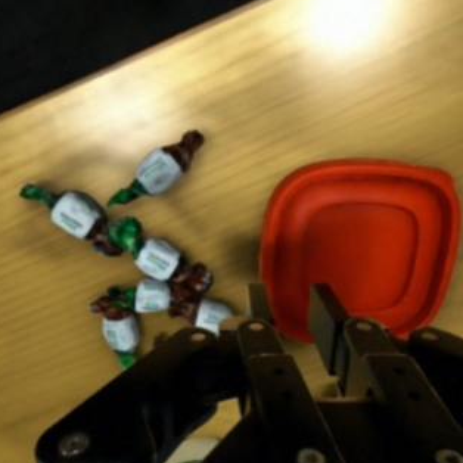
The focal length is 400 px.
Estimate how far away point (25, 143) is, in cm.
21.4
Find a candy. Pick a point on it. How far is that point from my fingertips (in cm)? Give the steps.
Where the fingertips would meet: at (285, 303), depth ≈ 17.2 cm
Candy: at (74, 217), depth ≈ 21.4 cm
Forward = object depth - fingertip depth = 21.4 - 17.2 = 4.2 cm
Right of the fingertips ≈ -10.8 cm
Down from the fingertips ≈ -4.2 cm
Total distance = √(forward² + right² + down²) = √(4.2² + (-10.8)² + (-4.2)²) = 12.3 cm
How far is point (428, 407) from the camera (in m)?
0.09
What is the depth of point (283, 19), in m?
0.20
